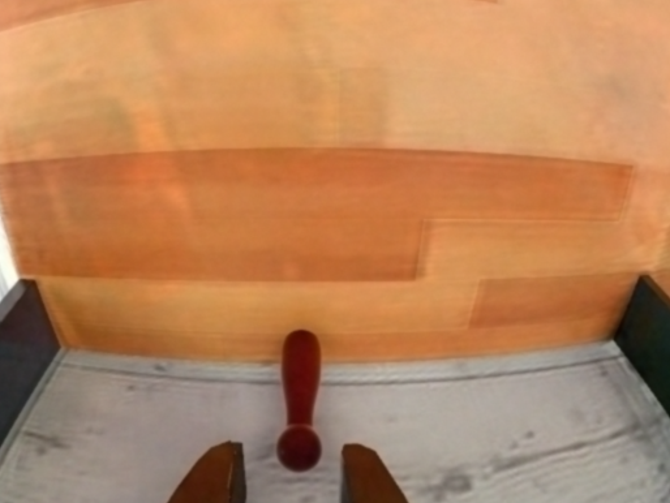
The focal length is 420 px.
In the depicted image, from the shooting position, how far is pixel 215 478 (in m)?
0.107

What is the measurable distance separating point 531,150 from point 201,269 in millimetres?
150

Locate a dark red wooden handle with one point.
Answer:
[295,364]

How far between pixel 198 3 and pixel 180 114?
0.140 ft

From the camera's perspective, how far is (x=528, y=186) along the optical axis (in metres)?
0.166

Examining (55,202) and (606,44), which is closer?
(606,44)

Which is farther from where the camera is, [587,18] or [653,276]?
[653,276]

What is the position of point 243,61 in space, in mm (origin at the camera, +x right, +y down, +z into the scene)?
(-32, -68, 137)

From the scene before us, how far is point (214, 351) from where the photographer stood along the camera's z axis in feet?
0.656

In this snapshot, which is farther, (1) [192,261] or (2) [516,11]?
(1) [192,261]

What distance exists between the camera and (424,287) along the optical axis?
18.7 centimetres

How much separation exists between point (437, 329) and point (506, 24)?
14.1cm

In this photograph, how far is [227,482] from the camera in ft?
0.346

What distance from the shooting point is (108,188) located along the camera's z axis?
156 millimetres

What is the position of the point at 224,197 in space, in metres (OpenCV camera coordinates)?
(-0.044, -0.021, 0.161)

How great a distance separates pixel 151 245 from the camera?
0.170 m

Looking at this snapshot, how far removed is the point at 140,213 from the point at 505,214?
15.6 centimetres

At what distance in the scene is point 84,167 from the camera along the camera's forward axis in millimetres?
151
